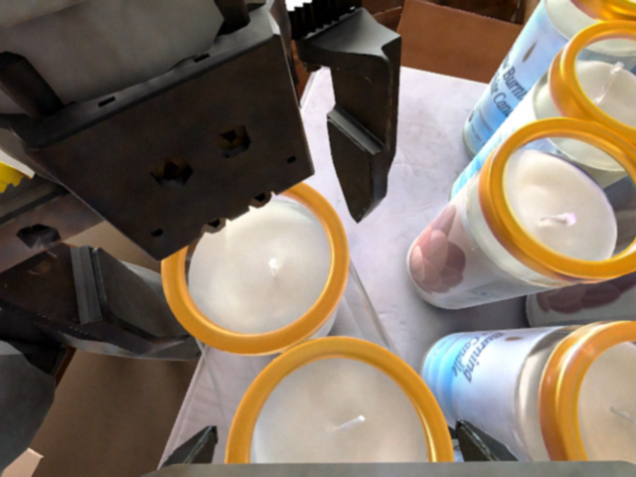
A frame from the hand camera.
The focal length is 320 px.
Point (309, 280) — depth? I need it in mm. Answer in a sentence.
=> Measured from the camera, point (309, 280) is 138 millimeters away.
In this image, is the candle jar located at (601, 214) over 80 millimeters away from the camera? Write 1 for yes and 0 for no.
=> 1
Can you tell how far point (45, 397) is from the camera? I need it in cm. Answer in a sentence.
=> From the viewpoint of this photo, point (45, 397) is 29.4 centimeters away.
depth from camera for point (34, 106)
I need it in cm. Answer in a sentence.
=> In this image, the depth of point (34, 106) is roughly 3.9 centimeters.
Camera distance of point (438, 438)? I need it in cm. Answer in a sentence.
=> In this image, the depth of point (438, 438) is roughly 9.6 centimeters.
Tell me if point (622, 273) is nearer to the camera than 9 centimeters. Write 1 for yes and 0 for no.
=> 0
